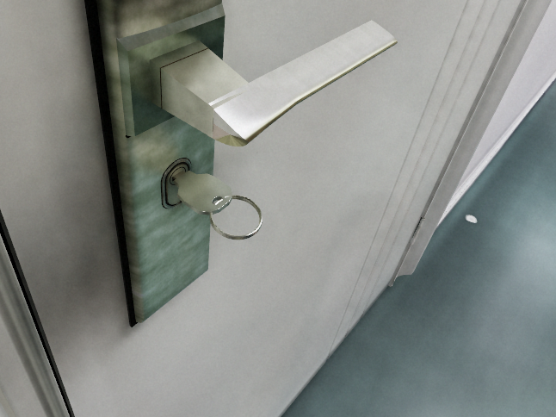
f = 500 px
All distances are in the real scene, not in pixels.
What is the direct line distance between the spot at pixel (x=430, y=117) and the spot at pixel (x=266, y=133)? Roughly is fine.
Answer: Around 0.47 m, point to point.
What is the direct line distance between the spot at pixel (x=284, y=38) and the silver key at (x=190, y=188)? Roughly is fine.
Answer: Around 0.12 m, point to point.
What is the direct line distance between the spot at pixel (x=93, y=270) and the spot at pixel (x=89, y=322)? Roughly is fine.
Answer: Around 0.05 m, point to point.
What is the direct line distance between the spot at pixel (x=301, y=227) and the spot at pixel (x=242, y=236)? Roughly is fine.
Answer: Around 0.30 m, point to point.
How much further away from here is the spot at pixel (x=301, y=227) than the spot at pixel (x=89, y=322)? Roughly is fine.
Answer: The spot at pixel (x=301, y=227) sits 0.23 m further back.
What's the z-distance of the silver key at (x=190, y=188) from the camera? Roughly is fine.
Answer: Roughly 0.29 m.
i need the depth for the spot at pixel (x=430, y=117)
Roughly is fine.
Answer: About 0.77 m from the camera.
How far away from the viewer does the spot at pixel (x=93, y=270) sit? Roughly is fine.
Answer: Depth: 0.31 m.
